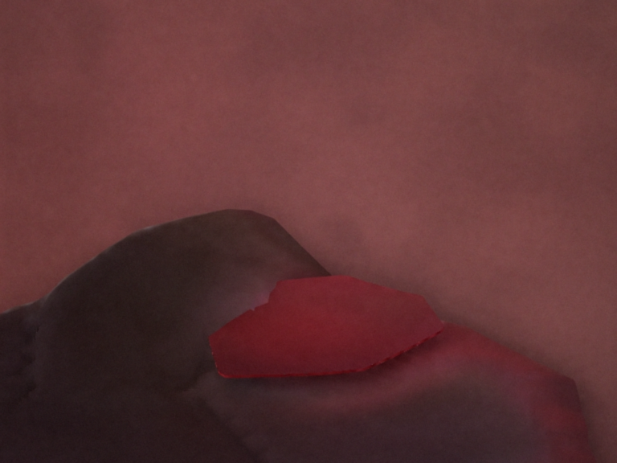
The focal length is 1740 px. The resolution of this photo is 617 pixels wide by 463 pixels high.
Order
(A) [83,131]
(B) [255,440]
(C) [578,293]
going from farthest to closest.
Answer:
1. (A) [83,131]
2. (C) [578,293]
3. (B) [255,440]

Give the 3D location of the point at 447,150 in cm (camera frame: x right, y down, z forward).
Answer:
(4.7, -2.7, 59.0)

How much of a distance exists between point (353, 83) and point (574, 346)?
0.126 meters

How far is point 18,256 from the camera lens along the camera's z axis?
1.858 feet

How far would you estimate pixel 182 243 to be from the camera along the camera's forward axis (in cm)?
51.1

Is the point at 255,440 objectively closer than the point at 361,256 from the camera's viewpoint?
Yes

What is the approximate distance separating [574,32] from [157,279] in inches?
7.80

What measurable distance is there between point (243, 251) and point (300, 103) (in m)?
0.100

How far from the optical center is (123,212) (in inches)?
22.67

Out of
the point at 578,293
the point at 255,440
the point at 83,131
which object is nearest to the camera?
the point at 255,440

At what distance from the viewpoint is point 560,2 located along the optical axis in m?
0.627

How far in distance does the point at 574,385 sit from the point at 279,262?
9.5 centimetres

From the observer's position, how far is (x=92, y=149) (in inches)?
23.25

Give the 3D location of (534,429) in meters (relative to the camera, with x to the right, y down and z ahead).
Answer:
(0.063, 0.056, 0.489)

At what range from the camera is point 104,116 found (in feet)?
1.964

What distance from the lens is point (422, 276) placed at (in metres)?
0.561

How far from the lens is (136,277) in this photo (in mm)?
504

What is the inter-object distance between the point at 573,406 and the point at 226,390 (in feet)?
0.331

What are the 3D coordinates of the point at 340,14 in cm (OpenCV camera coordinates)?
(1.1, -7.8, 62.4)

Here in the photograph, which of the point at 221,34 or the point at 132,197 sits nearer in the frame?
the point at 132,197

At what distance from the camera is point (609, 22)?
62.1cm

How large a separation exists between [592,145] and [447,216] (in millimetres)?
58
